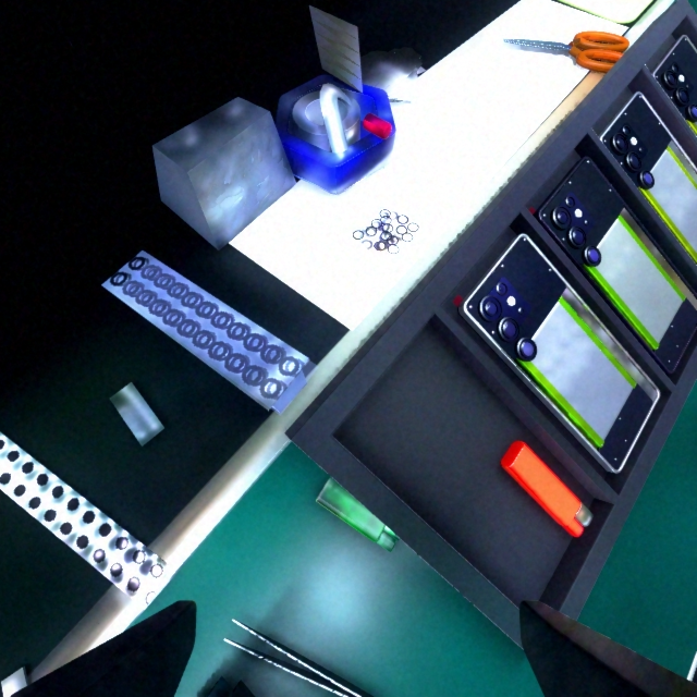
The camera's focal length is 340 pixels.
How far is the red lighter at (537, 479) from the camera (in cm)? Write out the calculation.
Actual size ~ 7.5 cm
Opposite edges: (507, 448), (583, 527)
Size in pixels = sqrt((583 - 507)**2 + (527 - 448)**2) = 110 px
Depth = focal length * actual size / size in pixels = 340 * 7.5 / 110 = 23.2 cm
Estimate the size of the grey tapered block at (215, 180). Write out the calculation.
Actual size ~ 12.8 cm
Opposite edges: (169, 207), (282, 143)
Size in pixels = sqrt((282 - 169)**2 + (207 - 143)**2) = 130 px
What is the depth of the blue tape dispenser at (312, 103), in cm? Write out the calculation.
Actual size ~ 10.8 cm
Opposite edges: (275, 117), (365, 84)
Size in pixels = sqrt((365 - 275)**2 + (117 - 84)**2) = 96 px
Depth = focal length * actual size / size in pixels = 340 * 10.8 / 96 = 38.3 cm
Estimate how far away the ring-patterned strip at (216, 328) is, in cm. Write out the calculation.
Actual size ~ 4.0 cm
Opposite edges: (198, 354), (231, 309)
Size in pixels = sqrt((231 - 198)**2 + (354 - 309)**2) = 56 px
Depth = focal length * actual size / size in pixels = 340 * 4.0 / 56 = 24.3 cm
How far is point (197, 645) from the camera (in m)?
0.221
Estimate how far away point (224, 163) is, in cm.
27.1
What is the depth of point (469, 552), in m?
0.204
